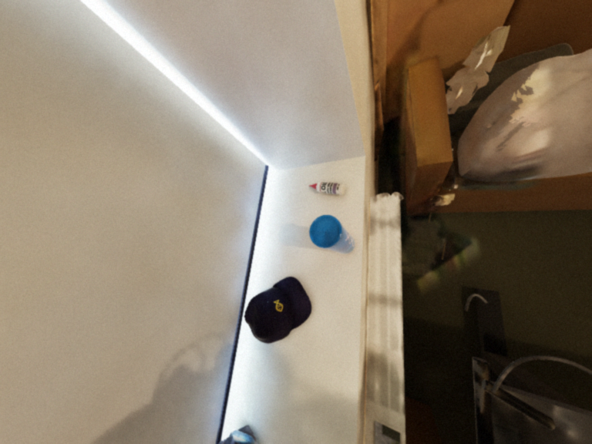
Prompt: Check whether the distance from the camera to the black cap at [287, 311] exceeds 40 centimetres. Answer in JSON.
Response: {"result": true}

Prompt: does the long white box at [384, 281] sit further than 40 centimetres away from the lens
Answer in JSON.
Response: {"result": true}

Prompt: Estimate the distance between the camera and the crumpled paper at [481, 54]. Use centimetres. Answer in JSON.
Response: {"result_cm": 65.1}

